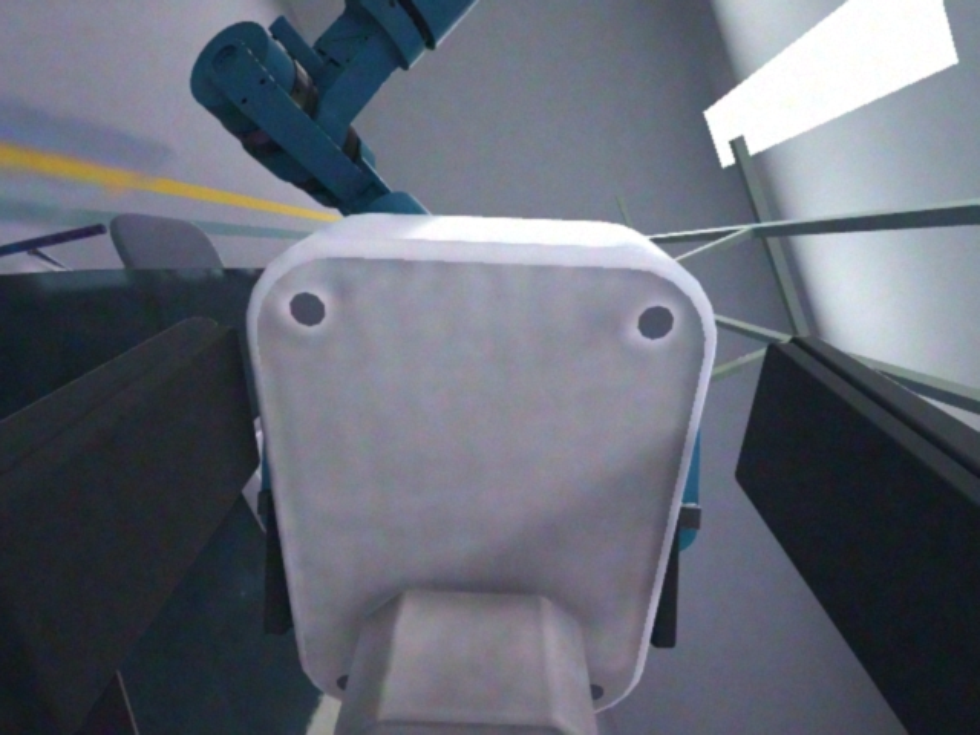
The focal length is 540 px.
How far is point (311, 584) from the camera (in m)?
0.084
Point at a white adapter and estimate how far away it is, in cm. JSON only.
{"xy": [539, 351], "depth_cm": 6.7}
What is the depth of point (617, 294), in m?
0.064
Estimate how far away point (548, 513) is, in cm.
7.8
